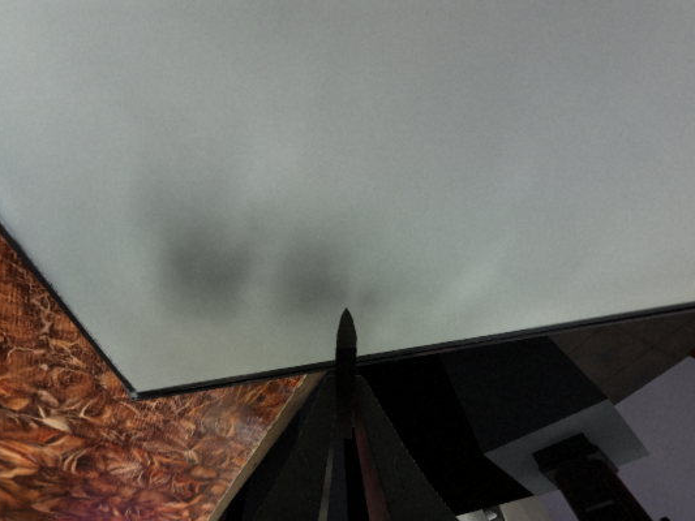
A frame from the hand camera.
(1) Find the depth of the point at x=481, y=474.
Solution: The depth is 768mm.
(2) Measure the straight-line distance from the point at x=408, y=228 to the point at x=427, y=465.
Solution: I'd say 926mm.
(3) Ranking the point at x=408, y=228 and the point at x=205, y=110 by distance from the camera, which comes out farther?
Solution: The point at x=408, y=228 is farther.
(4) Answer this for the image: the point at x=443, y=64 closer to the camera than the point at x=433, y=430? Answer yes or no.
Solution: yes
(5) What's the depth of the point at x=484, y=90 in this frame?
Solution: 114mm from the camera.
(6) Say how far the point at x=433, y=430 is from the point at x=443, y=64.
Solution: The distance is about 981mm.
